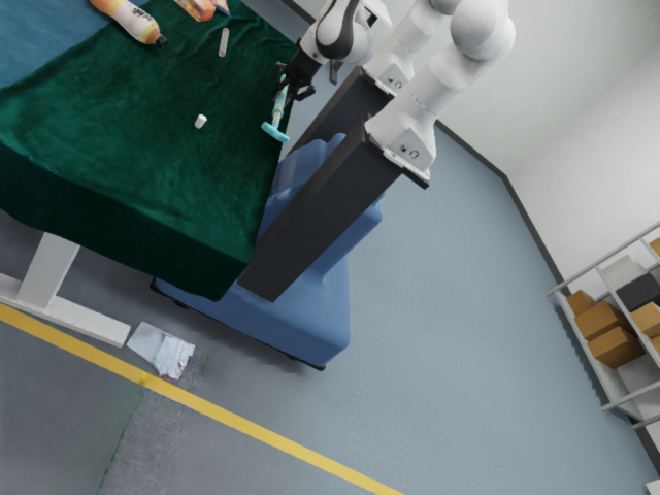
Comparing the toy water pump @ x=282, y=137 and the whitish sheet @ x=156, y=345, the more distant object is the whitish sheet.
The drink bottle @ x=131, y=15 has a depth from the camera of 1.07 meters.
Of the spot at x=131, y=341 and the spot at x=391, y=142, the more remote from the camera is the spot at x=131, y=341.
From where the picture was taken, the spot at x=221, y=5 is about 1.57 meters away.
